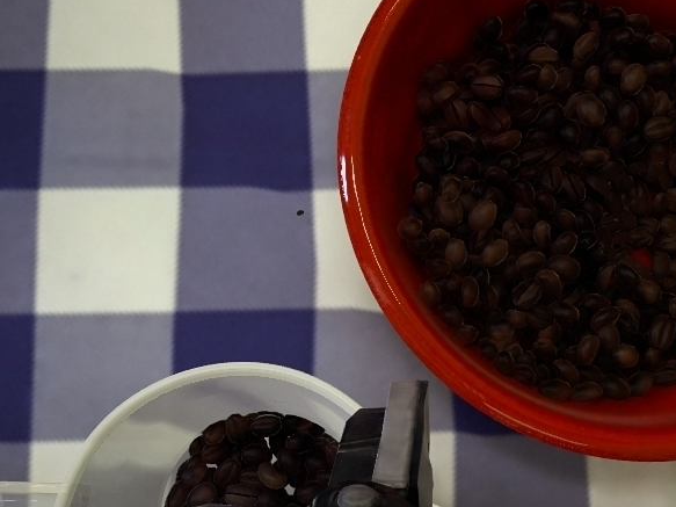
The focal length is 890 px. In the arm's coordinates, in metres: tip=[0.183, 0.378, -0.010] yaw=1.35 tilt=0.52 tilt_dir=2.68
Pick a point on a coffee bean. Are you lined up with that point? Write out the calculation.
Coffee bean: at (658, 339)
Going straight down, the gripper lands at: (551, 411)
Gap right in the picture: about 0.038 m
Gap up in the picture: about 0.023 m
Picture right, in the arm's axes = (cos(yaw), sin(yaw)) = (cos(1.35), sin(1.35)) = (0.219, 0.976)
Picture up, in the arm's axes = (-sin(yaw), cos(yaw)) = (-0.976, 0.219)
Move = gap right * picture right + gap up * picture up = 0.038 * (0.219, 0.976) + 0.023 * (-0.976, 0.219) = (-0.014, 0.042) m
New position = tip + move = (0.183, 0.378) + (-0.014, 0.042) = (0.169, 0.420) m
Distance to move = sqrt((-0.014)^2 + 0.042^2) = 0.044 m
Lined up (within 0.02 m)? 0.044 >= 0.02, so no
